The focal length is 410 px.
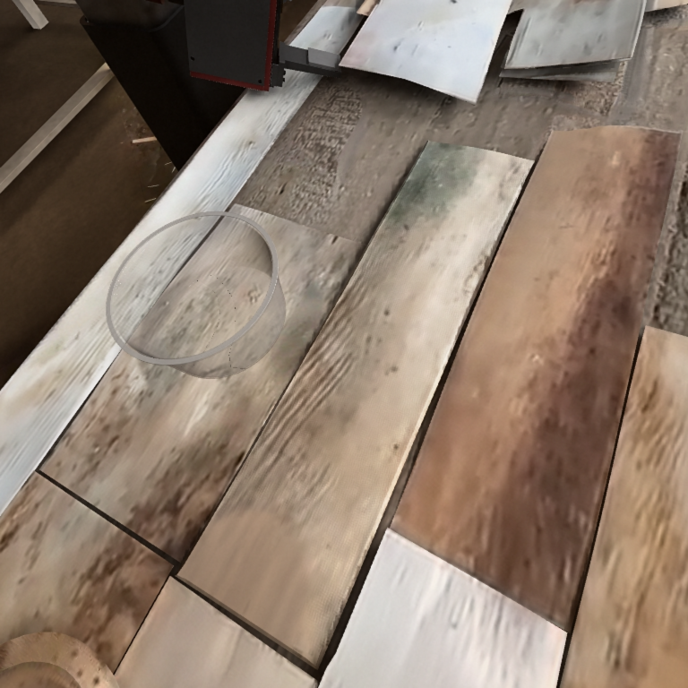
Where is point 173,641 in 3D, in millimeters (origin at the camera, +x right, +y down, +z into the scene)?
(-101, 177, 241)

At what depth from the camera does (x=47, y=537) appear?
0.28 m

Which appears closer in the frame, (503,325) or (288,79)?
(503,325)

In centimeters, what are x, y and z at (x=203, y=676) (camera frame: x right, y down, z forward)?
(-8.0, 18.9, 23.0)

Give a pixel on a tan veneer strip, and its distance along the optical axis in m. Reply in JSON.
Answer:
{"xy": [391, 305], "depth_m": 0.314}

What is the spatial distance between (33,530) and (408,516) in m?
0.27

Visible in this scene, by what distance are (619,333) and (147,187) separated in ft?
5.84

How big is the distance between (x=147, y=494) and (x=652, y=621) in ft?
1.01

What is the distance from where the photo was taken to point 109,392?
1.073ft

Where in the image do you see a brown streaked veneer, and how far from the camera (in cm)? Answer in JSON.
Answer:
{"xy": [570, 260], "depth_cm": 30.3}

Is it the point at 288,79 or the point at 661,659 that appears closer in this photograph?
the point at 661,659

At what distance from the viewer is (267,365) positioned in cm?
31.1

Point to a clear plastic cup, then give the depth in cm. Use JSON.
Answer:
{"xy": [244, 331], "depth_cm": 25.9}

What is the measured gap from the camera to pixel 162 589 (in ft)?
0.84

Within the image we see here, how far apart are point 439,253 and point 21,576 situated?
1.253 feet

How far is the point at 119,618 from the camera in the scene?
0.25 meters

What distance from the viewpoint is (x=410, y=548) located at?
240 millimetres

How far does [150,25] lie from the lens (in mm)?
546

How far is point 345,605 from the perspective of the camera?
239mm

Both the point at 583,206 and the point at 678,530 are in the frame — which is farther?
the point at 583,206
